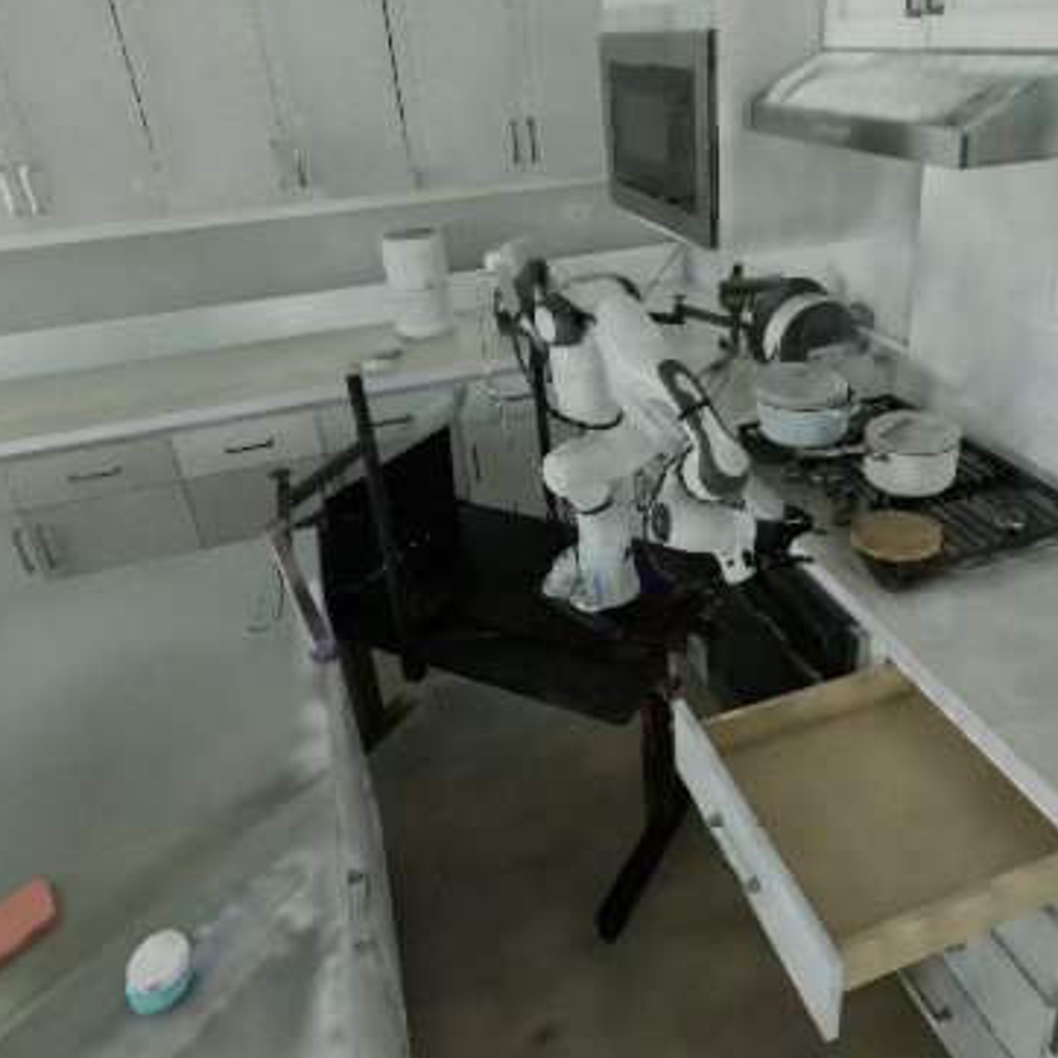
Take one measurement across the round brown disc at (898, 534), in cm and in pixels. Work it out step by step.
Real size: about 17.7 cm
Edges: (850, 534), (941, 534)
Size in pixels = 941 - 850 = 91 px
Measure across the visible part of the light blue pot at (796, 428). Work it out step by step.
Real size: about 24.3 cm
Edges: (760, 427), (859, 410)
Size in pixels = sqrt((859 - 760)^2 + (427 - 410)^2) = 100 px
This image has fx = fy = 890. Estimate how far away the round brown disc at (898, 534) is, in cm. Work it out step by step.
Depth = focal length * real size / size in pixels = 890 * 17.7 / 91 = 173.1 cm
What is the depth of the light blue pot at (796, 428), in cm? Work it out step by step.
Depth = focal length * real size / size in pixels = 890 * 24.3 / 100 = 216.3 cm
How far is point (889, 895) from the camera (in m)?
1.32
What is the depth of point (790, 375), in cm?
226.8
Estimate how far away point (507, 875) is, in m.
2.28
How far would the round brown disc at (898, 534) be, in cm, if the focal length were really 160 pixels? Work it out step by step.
Depth = focal length * real size / size in pixels = 160 * 17.7 / 91 = 31.1 cm
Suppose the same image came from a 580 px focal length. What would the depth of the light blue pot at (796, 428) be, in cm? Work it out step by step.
Depth = focal length * real size / size in pixels = 580 * 24.3 / 100 = 140.9 cm
